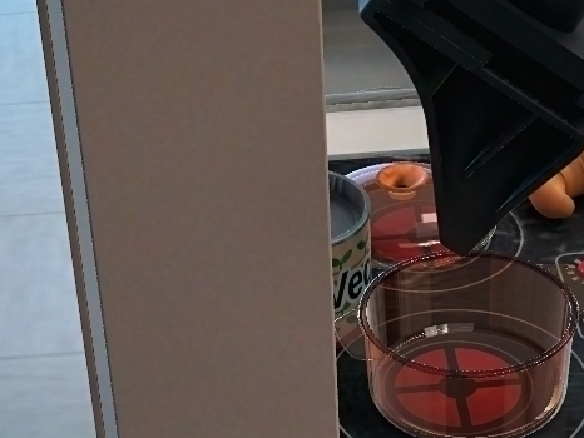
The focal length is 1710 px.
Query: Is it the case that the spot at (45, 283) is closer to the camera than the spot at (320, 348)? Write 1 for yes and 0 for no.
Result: 0
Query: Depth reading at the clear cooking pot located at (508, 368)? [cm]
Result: 64 centimeters
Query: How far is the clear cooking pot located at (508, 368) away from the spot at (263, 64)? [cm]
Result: 19 centimeters
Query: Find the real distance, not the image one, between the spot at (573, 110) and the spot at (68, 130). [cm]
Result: 22 centimeters
